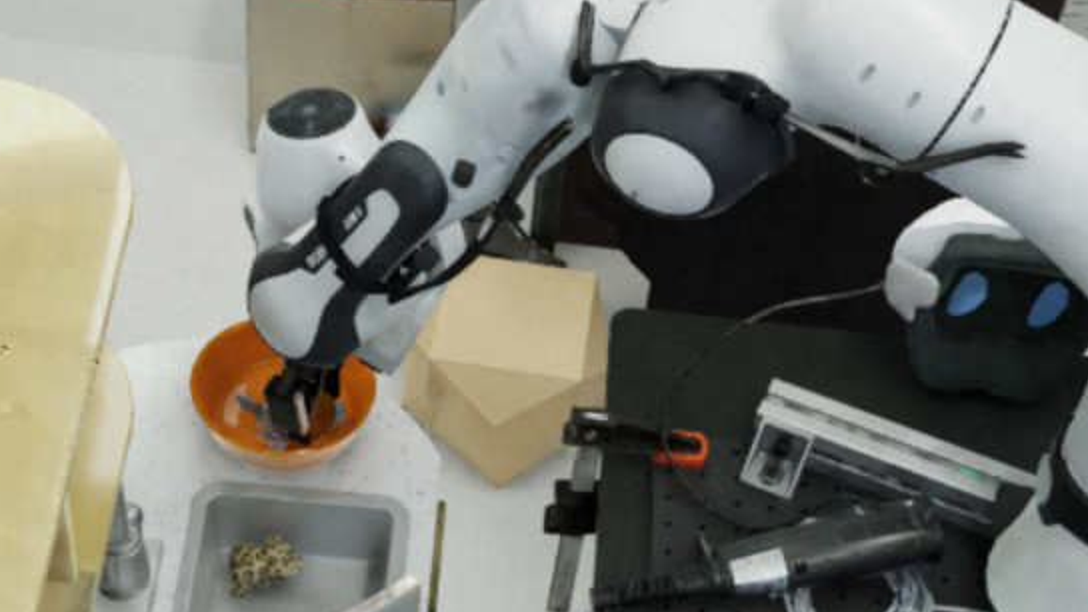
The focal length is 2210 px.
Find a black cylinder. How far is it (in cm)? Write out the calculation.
Position in the image: (899, 531)
Endpoints: (590, 588), (941, 526)
Apparent size = √((941 - 590)² + (588 - 526)²) = 356 px
True size ≈ 25.0 cm
Depth = focal length × true size / apparent size = 2210 × 25.0 / 356 = 155.2 cm
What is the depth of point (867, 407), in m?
1.723
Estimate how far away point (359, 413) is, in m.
1.941
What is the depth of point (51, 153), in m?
1.540
